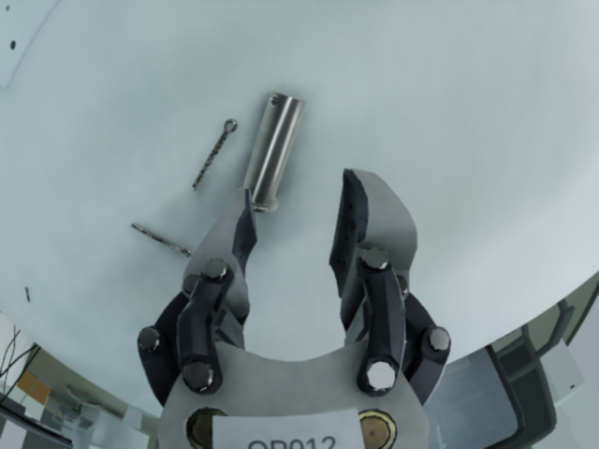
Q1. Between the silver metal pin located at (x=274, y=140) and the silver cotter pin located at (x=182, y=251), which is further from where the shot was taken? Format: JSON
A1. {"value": "silver cotter pin"}

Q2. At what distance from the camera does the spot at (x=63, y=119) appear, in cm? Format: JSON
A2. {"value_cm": 13.4}

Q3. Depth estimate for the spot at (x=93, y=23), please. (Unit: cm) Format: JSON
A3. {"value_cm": 10.3}

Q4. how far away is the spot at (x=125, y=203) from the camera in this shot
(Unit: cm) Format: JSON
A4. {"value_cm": 17.5}

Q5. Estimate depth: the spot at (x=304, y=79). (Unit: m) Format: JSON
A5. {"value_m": 0.137}

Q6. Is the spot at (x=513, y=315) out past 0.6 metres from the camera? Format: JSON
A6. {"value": false}

